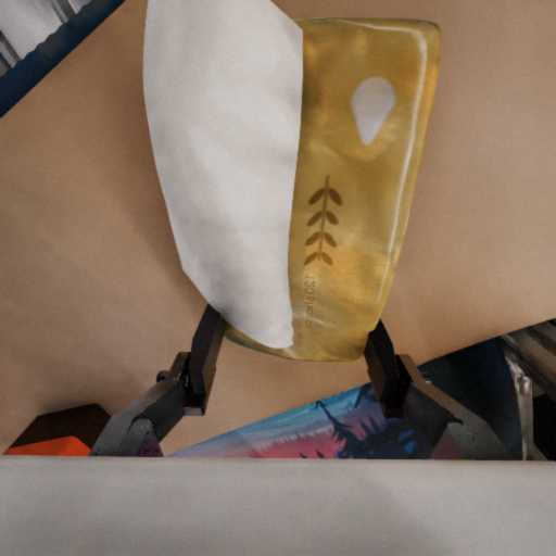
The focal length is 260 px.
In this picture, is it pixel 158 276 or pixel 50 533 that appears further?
pixel 158 276

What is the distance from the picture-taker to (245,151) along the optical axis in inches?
3.31

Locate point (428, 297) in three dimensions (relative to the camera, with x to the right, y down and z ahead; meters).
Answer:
(0.108, 0.014, 0.185)

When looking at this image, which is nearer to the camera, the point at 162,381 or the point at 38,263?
the point at 162,381

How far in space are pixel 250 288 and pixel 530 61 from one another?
0.566ft

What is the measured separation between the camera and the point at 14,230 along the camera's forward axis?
167 millimetres

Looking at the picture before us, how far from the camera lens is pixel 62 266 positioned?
6.94 inches

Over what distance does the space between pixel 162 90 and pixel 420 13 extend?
12.1 centimetres

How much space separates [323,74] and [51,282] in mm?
212

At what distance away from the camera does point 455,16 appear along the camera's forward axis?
11.6 centimetres

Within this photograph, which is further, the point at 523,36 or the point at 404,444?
the point at 404,444

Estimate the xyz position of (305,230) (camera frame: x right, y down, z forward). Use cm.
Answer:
(1.1, -1.9, 10.4)

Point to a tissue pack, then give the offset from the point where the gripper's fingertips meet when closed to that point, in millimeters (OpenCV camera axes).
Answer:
(261, 184), offset (-13, -51, -64)

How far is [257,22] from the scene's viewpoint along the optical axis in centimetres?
7.4

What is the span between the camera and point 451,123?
0.135m

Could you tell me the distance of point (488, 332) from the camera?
0.199m

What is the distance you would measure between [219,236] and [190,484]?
73mm

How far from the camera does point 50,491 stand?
0.060 m
